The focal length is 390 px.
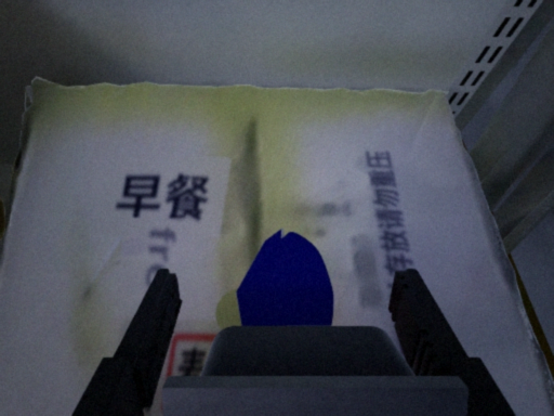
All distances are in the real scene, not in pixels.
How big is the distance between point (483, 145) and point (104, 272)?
41.3cm

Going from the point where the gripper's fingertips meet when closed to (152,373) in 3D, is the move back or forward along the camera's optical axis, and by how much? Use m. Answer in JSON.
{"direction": "back", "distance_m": 0.028}

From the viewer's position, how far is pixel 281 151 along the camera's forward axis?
0.239 meters

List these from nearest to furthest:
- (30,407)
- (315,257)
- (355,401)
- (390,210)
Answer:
(355,401)
(315,257)
(30,407)
(390,210)

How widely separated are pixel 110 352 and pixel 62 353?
0.022 m

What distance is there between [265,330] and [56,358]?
169mm

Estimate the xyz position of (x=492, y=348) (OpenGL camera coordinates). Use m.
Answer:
(0.108, -0.070, -0.196)

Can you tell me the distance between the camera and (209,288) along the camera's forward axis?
19.6 centimetres

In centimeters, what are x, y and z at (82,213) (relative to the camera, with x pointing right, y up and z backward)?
(-10.3, -0.3, -20.8)

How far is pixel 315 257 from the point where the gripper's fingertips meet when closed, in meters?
0.015

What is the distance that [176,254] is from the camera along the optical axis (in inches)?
7.98

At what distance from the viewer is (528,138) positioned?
1.273 feet

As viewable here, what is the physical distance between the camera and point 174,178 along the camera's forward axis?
223 mm

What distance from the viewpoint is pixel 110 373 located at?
8.7 cm

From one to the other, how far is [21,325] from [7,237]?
0.155ft

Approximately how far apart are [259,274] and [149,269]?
0.317ft

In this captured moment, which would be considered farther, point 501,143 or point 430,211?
point 501,143

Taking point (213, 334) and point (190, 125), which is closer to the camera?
point (213, 334)

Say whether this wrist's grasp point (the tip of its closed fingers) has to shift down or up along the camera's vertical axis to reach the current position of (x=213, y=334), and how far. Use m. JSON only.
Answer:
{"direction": "down", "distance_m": 0.033}

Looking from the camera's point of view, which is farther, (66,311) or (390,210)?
(390,210)

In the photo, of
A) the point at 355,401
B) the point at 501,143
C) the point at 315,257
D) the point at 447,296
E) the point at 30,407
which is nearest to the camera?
the point at 355,401

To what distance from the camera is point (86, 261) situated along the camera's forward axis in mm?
197

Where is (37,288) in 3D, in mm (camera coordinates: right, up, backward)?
(-116, -39, -189)

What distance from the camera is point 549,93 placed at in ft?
1.140

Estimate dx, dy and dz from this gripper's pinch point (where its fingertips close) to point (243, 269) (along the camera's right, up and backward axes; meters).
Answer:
(-0.020, -0.005, -0.073)

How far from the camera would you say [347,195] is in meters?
0.230

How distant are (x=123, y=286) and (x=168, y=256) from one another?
26mm
